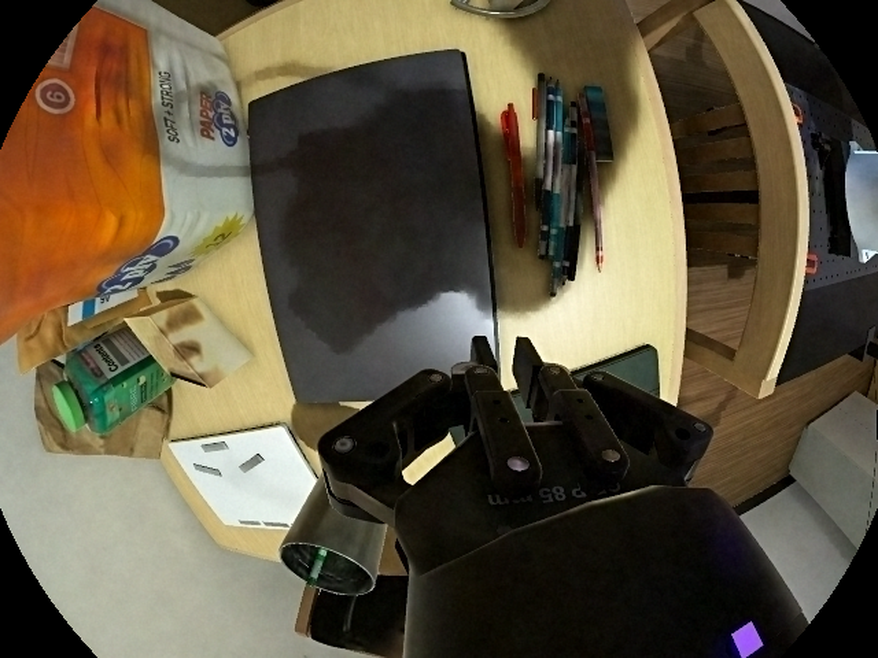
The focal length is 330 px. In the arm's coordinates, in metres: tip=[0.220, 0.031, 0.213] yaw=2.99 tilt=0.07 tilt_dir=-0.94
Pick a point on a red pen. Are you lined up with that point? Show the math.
Red pen: at (513, 144)
Where the gripper would land: (483, 301)
Gap right in the image ≈ 0.021 m
Gap up in the image ≈ 0.148 m
Image right, in the arm's axes = (cos(yaw), sin(yaw)) = (cos(2.99), sin(2.99)) = (-0.989, 0.151)
Image up, in the arm's axes = (-sin(yaw), cos(yaw)) = (-0.151, -0.989)
Move = gap right × image right + gap up × image up = 0.021 × (-0.989, 0.151) + 0.148 × (-0.151, -0.989) = (-0.043, -0.143) m
New position = tip + move = (0.220, 0.031) + (-0.043, -0.143) = (0.177, -0.112) m
Length of the move = √((-0.043)² + (-0.143)²) = 0.149 m
Lined up (within 0.02 m)? 0.149 ≥ 0.02, so no
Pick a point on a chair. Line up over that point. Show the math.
Chair: at (762, 328)
Where the gripper would land: (483, 301)
Gap right in the image ≈ 0.315 m
Gap up in the image ≈ 0.008 m (as if seen from straight overhead; perspective puts the point's pixel below the landing spot)
Image right, in the arm's axes = (cos(yaw), sin(yaw)) = (cos(2.99), sin(2.99)) = (-0.989, 0.151)
Image up, in the arm's axes = (-sin(yaw), cos(yaw)) = (-0.151, -0.989)
Move = gap right × image right + gap up × image up = 0.315 × (-0.989, 0.151) + 0.008 × (-0.151, -0.989) = (-0.313, 0.040) m
New position = tip + move = (0.220, 0.031) + (-0.313, 0.040) = (-0.093, 0.071) m
Length of the move = √((-0.313)² + 0.040²) = 0.316 m
Lined up before the move (within 0.02 m)? 0.316 ≥ 0.02, so no
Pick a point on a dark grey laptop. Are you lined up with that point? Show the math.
Dark grey laptop: at (386, 169)
Where the gripper would land: (483, 301)
Gap right in the image ≈ -0.094 m
Gap up in the image ≈ 0.117 m
Image right, in the arm's axes = (cos(yaw), sin(yaw)) = (cos(2.99), sin(2.99)) = (-0.989, 0.151)
Image up, in the arm's axes = (-sin(yaw), cos(yaw)) = (-0.151, -0.989)
Move = gap right × image right + gap up × image up = -0.094 × (-0.989, 0.151) + 0.117 × (-0.151, -0.989) = (0.075, -0.130) m
New position = tip + move = (0.220, 0.031) + (0.075, -0.130) = (0.295, -0.099) m
Length of the move = √(0.075² + (-0.130)²) = 0.150 m
Lined up (within 0.02 m)? 0.150 ≥ 0.02, so no
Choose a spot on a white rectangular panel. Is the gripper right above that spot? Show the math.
White rectangular panel: at (276, 477)
Where the gripper would land: (483, 301)
Gap right in the image ≈ -0.265 m
Gap up in the image ≈ -0.269 m
Image right, in the arm's axes = (cos(yaw), sin(yaw)) = (cos(2.99), sin(2.99)) = (-0.989, 0.151)
Image up, in the arm's axes = (-sin(yaw), cos(yaw)) = (-0.151, -0.989)
Move = gap right × image right + gap up × image up = -0.265 × (-0.989, 0.151) + (-0.269) × (-0.151, -0.989) = (0.303, 0.226) m
New position = tip + move = (0.220, 0.031) + (0.303, 0.226) = (0.523, 0.257) m
Length of the move = √(0.303² + 0.226²) = 0.378 m
Lined up (within 0.02 m)? 0.378 ≥ 0.02, so no
